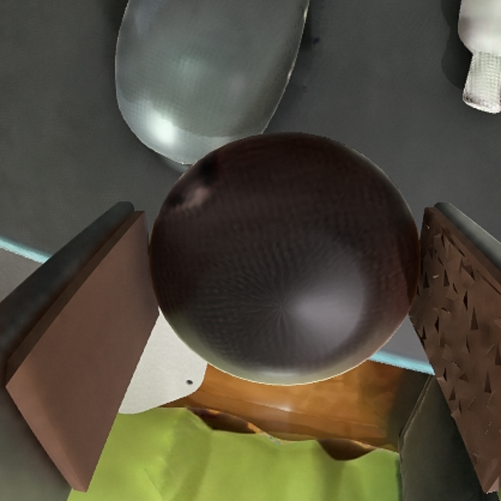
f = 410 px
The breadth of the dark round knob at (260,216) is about 0.05 m.
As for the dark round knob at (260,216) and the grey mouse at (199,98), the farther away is the grey mouse.
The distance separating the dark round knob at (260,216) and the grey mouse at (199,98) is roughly 0.07 m.
